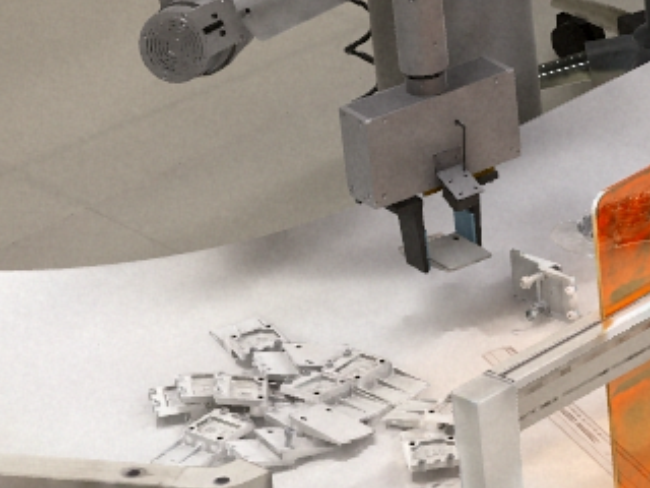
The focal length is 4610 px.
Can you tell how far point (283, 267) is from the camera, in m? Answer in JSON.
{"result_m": 4.13}
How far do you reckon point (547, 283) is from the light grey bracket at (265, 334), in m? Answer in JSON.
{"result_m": 0.25}
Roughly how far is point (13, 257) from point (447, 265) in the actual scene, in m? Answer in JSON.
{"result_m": 2.00}
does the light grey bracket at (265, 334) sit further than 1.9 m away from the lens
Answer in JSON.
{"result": true}
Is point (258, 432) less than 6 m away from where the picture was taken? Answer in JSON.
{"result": true}
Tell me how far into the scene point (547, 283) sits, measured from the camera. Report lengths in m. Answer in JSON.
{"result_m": 3.97}
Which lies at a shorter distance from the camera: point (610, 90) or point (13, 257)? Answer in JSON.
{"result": "point (610, 90)"}
